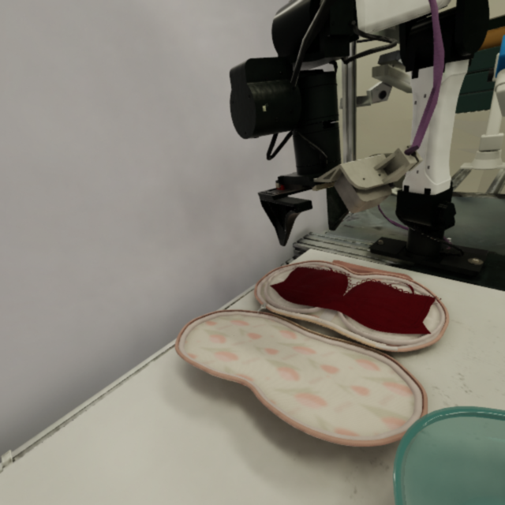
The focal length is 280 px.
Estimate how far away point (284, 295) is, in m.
0.524
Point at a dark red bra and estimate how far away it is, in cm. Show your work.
Location: (392, 306)
Opposite edges: (279, 283), (427, 314)
Size in the image = √((427 - 279)² + (314 - 283)²) = 151 px
Physical size ≈ 25.4 cm
Depth = focal length × physical size / size in the image = 280 × 25.4 / 151 = 47.1 cm
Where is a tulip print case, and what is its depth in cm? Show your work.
Location: (259, 344)
Opposite edges: (196, 317), (404, 366)
Size in the image = √((404 - 196)² + (366 - 317)²) = 214 px
Physical size ≈ 31.2 cm
Depth = focal length × physical size / size in the image = 280 × 31.2 / 214 = 40.8 cm
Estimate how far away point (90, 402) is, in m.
0.419
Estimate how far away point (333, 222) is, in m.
0.440
